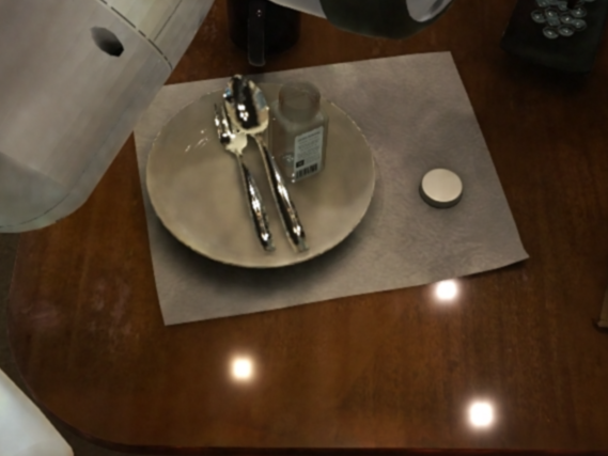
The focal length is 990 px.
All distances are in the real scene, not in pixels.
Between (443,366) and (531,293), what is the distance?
0.117 metres

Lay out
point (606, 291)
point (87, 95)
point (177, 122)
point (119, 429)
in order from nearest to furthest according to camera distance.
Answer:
1. point (87, 95)
2. point (119, 429)
3. point (606, 291)
4. point (177, 122)

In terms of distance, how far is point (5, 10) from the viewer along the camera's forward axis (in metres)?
0.364

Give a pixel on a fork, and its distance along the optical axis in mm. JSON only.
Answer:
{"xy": [256, 210], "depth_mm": 944}

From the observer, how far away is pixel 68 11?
1.213 ft

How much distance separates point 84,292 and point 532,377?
1.351ft

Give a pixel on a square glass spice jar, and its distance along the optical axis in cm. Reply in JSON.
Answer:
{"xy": [287, 136], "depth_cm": 90.6}

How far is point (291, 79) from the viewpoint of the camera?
1.056 meters

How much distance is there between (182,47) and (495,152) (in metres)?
0.645

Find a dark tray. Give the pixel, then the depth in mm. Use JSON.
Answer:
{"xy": [516, 33], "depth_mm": 1072}

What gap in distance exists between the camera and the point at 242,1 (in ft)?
3.323

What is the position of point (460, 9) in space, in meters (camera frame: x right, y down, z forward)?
(0.178, -0.250, 1.123)

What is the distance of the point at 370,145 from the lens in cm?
101.1

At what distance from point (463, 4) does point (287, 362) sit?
491 mm

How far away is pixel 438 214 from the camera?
0.968 meters

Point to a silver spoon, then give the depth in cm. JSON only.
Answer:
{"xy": [253, 108], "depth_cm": 101.0}

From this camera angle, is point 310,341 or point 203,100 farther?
point 203,100

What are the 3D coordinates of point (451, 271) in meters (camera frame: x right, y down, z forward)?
(0.139, 0.041, 0.930)

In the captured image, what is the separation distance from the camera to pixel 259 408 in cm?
85.4

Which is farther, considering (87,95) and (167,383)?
(167,383)

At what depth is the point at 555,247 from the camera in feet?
3.123
